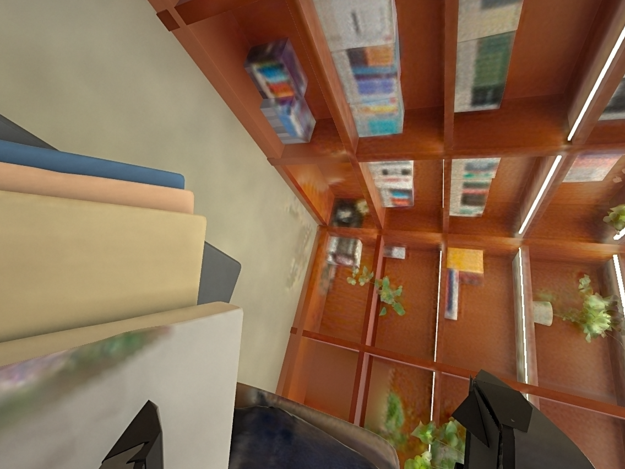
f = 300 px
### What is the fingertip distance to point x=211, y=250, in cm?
20.2

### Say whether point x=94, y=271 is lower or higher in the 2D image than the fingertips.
higher

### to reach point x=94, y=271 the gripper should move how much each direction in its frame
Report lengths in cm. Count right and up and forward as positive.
-9.1, +5.3, +1.0

